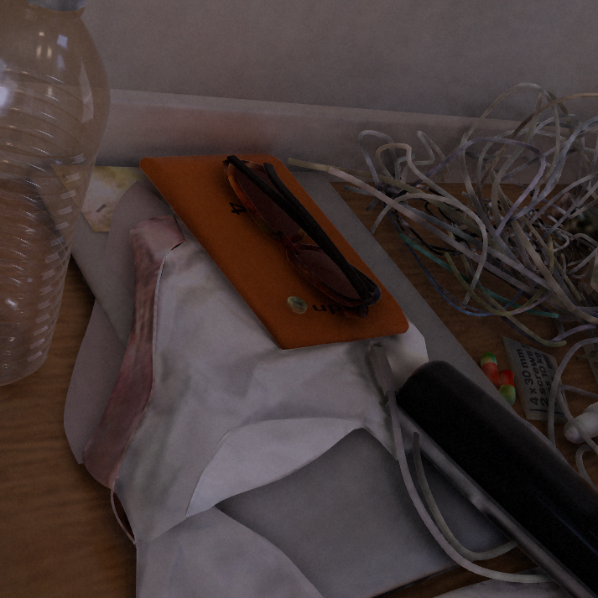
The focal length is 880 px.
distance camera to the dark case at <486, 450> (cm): 43.8
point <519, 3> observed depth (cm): 66.4
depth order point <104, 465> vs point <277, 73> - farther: point <277, 73>
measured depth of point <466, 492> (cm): 44.5
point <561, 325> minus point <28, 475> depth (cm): 25.5
